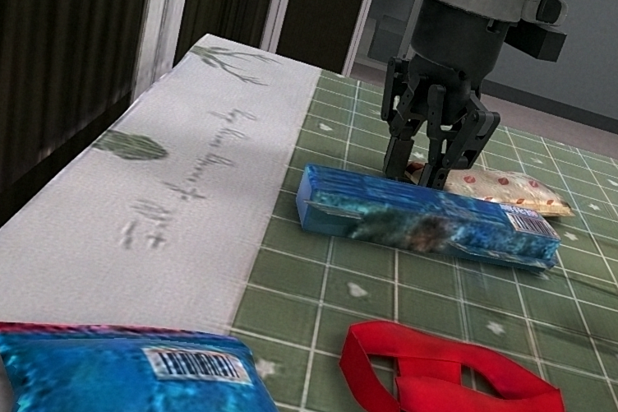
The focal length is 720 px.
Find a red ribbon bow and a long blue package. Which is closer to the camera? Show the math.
Red ribbon bow: at (426, 381), depth ≈ 39.9 cm
Long blue package: at (483, 236), depth ≈ 57.0 cm
Depths: 39.9 < 57.0
Closer to the camera: red ribbon bow
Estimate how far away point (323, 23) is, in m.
1.712
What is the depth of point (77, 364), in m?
0.321
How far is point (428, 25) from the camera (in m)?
0.584
